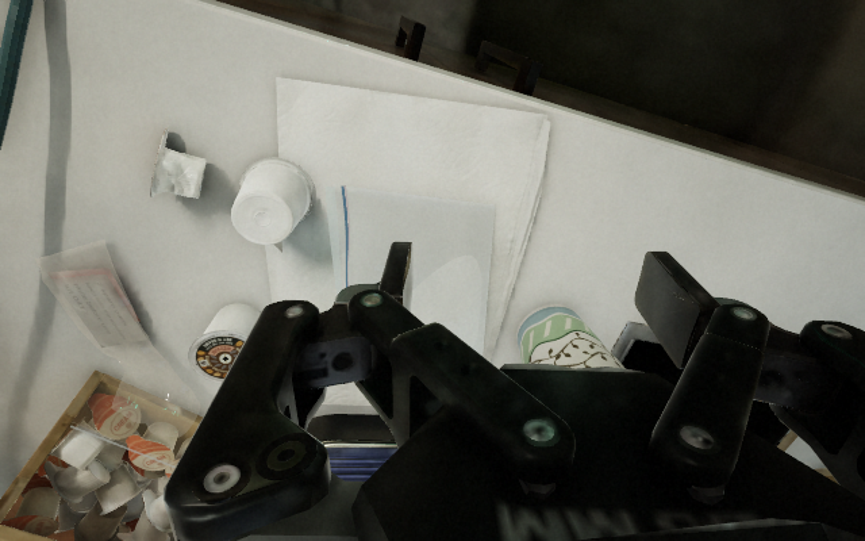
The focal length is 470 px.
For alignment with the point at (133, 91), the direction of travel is left.
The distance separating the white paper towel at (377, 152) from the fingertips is 181 mm.
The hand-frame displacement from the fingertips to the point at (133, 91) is 221 mm left, 42 mm up and 145 mm forward.
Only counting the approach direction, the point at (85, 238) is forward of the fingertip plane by 141 mm.
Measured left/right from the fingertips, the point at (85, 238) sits 281 mm left.
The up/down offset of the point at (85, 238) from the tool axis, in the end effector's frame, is 55 mm down.
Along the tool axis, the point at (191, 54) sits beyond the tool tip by 150 mm.
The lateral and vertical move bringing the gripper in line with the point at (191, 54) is 182 mm left and 62 mm up.
